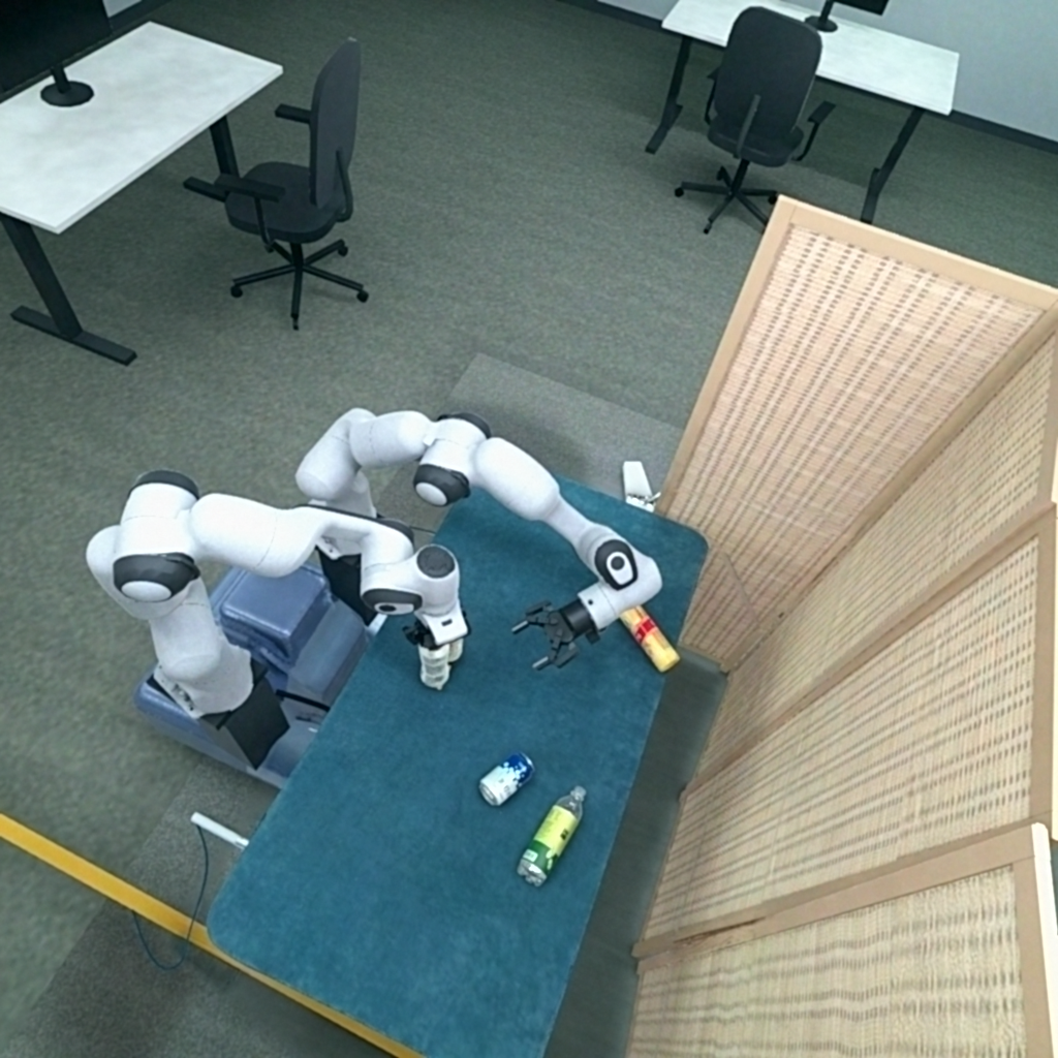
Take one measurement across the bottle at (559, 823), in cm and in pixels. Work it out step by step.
True span: about 22.2 cm
Opposite edges: (526, 880), (581, 788)
Span in the image = sqrt((581 - 526)^2 + (880 - 788)^2) = 107 px
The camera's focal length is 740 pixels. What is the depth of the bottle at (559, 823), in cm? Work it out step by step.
Depth = focal length * true span / span in the image = 740 * 22.2 / 107 = 153.5 cm
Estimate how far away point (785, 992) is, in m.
1.20
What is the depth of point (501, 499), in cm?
147.5
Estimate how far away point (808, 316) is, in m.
1.53
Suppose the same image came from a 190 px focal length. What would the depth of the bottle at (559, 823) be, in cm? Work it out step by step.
Depth = focal length * true span / span in the image = 190 * 22.2 / 107 = 39.4 cm
